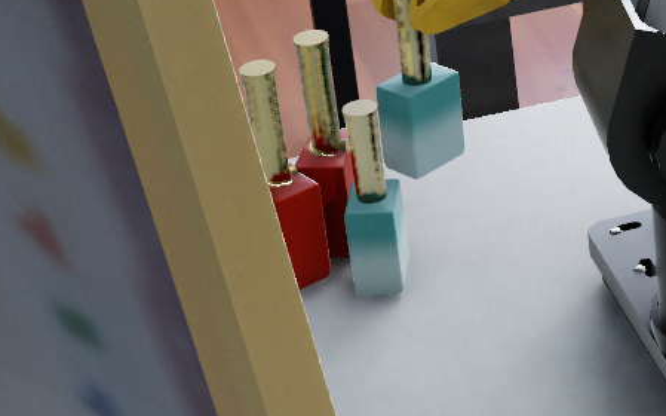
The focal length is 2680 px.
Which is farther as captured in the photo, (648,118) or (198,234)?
(648,118)

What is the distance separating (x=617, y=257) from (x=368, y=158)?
11.0cm

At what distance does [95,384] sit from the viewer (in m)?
0.637

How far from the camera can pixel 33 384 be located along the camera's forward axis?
2.172ft

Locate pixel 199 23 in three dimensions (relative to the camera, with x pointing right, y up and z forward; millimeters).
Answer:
(-27, 37, 531)

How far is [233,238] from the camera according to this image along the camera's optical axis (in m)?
0.555

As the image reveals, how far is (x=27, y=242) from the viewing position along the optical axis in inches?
24.40

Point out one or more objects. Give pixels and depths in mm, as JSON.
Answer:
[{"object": "turquoise polish bottle", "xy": [411, 128], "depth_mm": 1120}]

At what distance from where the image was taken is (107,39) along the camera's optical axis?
53.4 centimetres

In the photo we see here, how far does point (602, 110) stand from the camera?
952 millimetres

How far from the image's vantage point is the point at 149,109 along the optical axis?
0.538 metres

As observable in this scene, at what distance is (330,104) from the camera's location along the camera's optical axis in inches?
44.64

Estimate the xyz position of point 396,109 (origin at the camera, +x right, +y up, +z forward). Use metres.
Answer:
(0.027, 0.041, 1.122)

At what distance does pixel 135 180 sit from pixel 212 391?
0.174 ft

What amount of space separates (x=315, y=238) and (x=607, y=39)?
215 millimetres

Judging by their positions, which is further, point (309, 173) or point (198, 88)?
point (309, 173)

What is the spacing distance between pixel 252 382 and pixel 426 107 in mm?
558

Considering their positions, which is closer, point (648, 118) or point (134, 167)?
point (134, 167)
